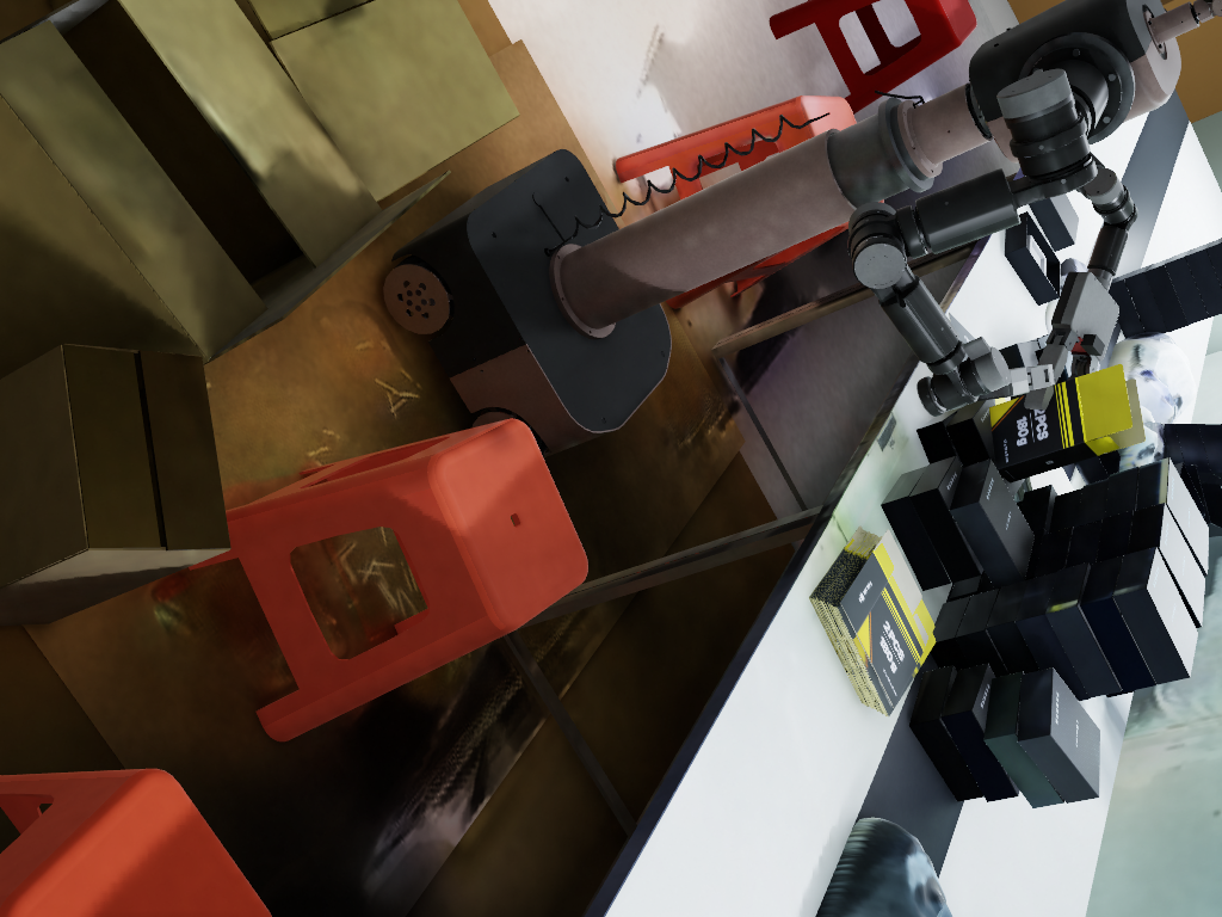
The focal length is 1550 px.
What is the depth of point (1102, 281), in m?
2.780
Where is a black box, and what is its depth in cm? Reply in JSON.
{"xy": [1149, 585], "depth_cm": 236.9}
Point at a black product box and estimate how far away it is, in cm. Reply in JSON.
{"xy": [1056, 737], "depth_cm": 231.9}
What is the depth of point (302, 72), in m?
2.346
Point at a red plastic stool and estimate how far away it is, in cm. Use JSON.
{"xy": [431, 500], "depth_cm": 215.1}
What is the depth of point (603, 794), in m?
2.963
